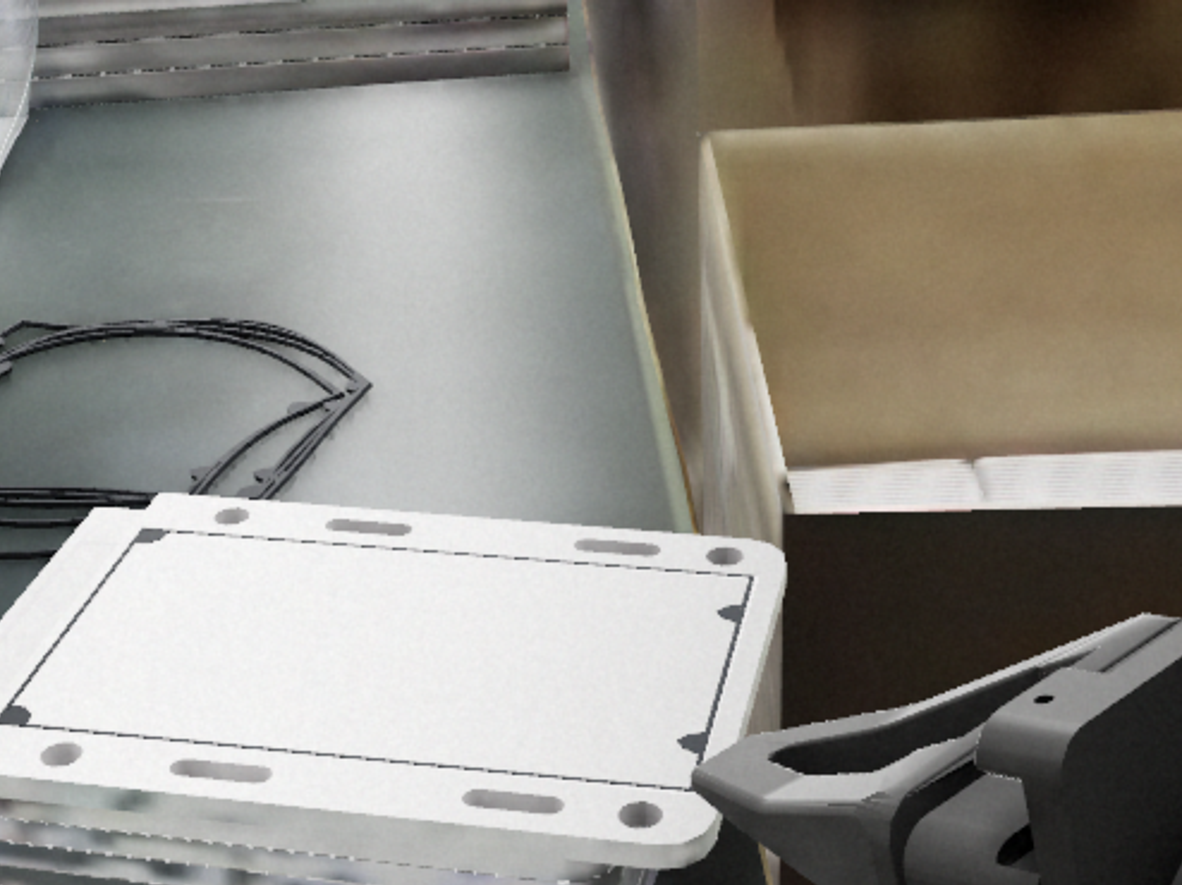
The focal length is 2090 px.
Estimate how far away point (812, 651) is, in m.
0.848
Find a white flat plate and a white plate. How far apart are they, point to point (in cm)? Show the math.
White flat plate: pixel (364, 647), depth ≈ 41.8 cm
White plate: pixel (190, 850), depth ≈ 38.9 cm
Gap in the image plane ≈ 4.8 cm
Depth gap = 41.8 - 38.9 = 2.9 cm
Straight-line distance = √(gap in the image plane² + depth gap²) = √(4.8² + 2.9²) = 5.6 cm
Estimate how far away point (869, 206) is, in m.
1.176
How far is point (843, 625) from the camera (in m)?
0.841
